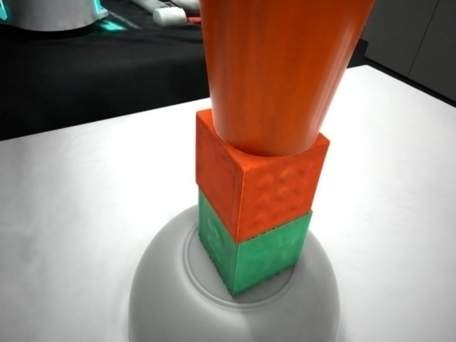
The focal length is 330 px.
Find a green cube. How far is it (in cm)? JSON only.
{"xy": [270, 247], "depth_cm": 20.0}
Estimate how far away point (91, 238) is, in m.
0.315
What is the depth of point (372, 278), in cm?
31.1
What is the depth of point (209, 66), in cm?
14.5
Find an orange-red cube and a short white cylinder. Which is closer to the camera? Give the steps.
Orange-red cube: at (230, 171), depth ≈ 16.2 cm
Short white cylinder: at (177, 15), depth ≈ 65.7 cm
Compare the depths: 16.2 < 65.7
Closer to the camera: orange-red cube
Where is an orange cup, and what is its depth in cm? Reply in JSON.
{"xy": [276, 48], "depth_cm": 11.9}
